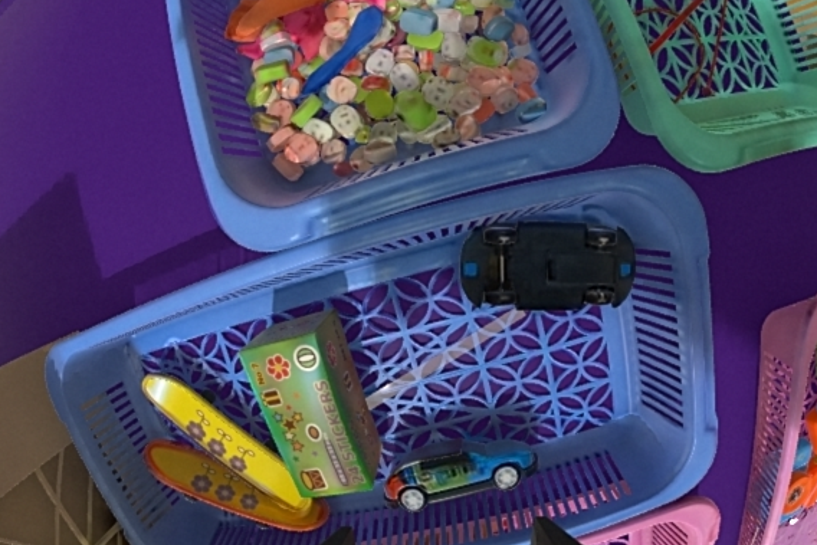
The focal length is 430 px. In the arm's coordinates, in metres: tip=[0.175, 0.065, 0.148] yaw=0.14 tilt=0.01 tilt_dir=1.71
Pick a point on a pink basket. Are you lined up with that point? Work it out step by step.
Pink basket: at (787, 345)
Spot straight below the gripper: (442, 403)
Offset right in the image ≈ 0.156 m
Offset up in the image ≈ 0.031 m
Image right, in the arm's axes = (cos(yaw), sin(yaw)) = (cos(0.14), sin(0.14)) = (0.990, 0.140)
Image up, in the arm's axes = (-sin(yaw), cos(yaw)) = (-0.140, 0.990)
Move = offset right · image right + offset up · image up = 0.156 · (0.990, 0.140) + 0.031 · (-0.140, 0.990) = (0.150, 0.053) m
New position = tip + move = (0.175, 0.065) + (0.150, 0.053) = (0.325, 0.118) m
Length of the move = √(0.150² + 0.053²) = 0.159 m
Lined up (within 0.02 m)? 0.159 ≥ 0.02, so no
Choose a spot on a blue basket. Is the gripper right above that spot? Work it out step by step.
Blue basket: at (652, 463)
Spot straight below the gripper: (442, 403)
Offset right in the image ≈ 0.090 m
Offset up in the image ≈ -0.021 m
Image right, in the arm's axes = (cos(yaw), sin(yaw)) = (cos(0.14), sin(0.14)) = (0.990, 0.140)
Image up, in the arm's axes = (-sin(yaw), cos(yaw)) = (-0.140, 0.990)
Move = offset right · image right + offset up · image up = 0.090 · (0.990, 0.140) + (-0.021) · (-0.140, 0.990) = (0.092, -0.008) m
New position = tip + move = (0.175, 0.065) + (0.092, -0.008) = (0.267, 0.057) m
Length of the move = √(0.092² + (-0.008)²) = 0.092 m
Lined up (within 0.02 m)? 0.092 ≥ 0.02, so no
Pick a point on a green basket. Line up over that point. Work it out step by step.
Green basket: at (727, 127)
Spot straight below the gripper: (442, 403)
Offset right in the image ≈ 0.107 m
Offset up in the image ≈ 0.118 m
Image right, in the arm's axes = (cos(yaw), sin(yaw)) = (cos(0.14), sin(0.14)) = (0.990, 0.140)
Image up, in the arm's axes = (-sin(yaw), cos(yaw)) = (-0.140, 0.990)
Move = offset right · image right + offset up · image up = 0.107 · (0.990, 0.140) + 0.118 · (-0.140, 0.990) = (0.089, 0.132) m
New position = tip + move = (0.175, 0.065) + (0.089, 0.132) = (0.264, 0.197) m
Length of the move = √(0.089² + 0.132²) = 0.159 m
Lined up before the move (within 0.02 m)? 0.159 ≥ 0.02, so no
